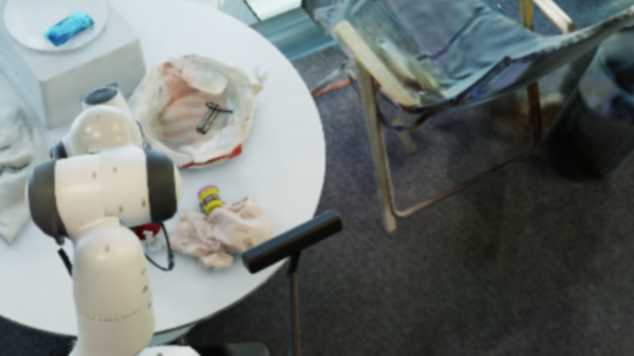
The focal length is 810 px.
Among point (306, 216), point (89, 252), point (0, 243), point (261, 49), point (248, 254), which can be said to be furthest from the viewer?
point (261, 49)

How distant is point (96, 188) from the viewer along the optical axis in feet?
3.627

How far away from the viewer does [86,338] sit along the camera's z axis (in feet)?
3.766

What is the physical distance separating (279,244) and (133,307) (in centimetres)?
26.4

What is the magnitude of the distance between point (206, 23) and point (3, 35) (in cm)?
54.2

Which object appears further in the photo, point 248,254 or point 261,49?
point 261,49

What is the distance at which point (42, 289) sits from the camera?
5.669 feet

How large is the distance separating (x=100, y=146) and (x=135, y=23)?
1072 mm

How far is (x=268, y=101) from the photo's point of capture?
2.081 meters

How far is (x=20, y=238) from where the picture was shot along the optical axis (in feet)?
5.849

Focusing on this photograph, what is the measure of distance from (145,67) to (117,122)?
2.800 feet

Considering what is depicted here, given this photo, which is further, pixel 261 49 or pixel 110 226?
pixel 261 49

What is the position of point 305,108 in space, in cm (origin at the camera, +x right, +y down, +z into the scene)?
(-3.1, -17.9, 208.5)

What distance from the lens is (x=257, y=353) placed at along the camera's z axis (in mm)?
1757

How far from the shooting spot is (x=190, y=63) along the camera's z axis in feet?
6.432

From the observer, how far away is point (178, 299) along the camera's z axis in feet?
5.771

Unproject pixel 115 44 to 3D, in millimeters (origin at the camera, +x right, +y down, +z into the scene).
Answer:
(-476, -317, 1907)
